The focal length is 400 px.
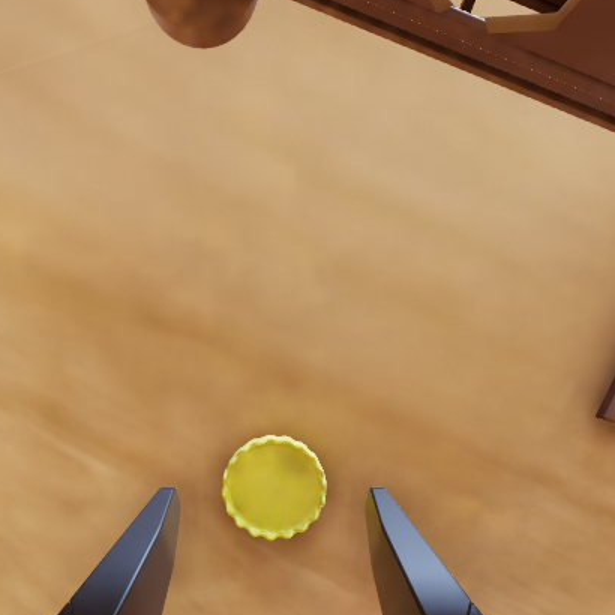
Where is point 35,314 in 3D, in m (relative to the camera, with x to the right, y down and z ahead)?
(-0.084, 0.005, 0.116)

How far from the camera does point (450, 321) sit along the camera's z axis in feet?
0.410

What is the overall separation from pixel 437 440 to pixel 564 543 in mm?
55

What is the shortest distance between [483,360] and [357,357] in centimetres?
3.9

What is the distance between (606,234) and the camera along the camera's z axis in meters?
0.130

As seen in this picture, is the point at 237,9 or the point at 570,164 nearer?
the point at 237,9

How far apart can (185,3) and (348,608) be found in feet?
0.518

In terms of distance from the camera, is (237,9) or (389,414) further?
(389,414)

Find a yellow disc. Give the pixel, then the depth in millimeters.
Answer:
[264, 476], 112 millimeters

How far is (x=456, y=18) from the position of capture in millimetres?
73

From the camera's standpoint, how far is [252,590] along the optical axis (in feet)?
0.369

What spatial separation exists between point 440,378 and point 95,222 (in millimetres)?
114

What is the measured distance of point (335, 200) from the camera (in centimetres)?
12.5

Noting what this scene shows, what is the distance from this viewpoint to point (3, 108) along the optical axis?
0.396 feet

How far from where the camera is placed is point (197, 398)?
0.384 feet

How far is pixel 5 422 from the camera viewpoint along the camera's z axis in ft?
0.367

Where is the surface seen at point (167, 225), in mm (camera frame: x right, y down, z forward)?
(-43, -21, 121)
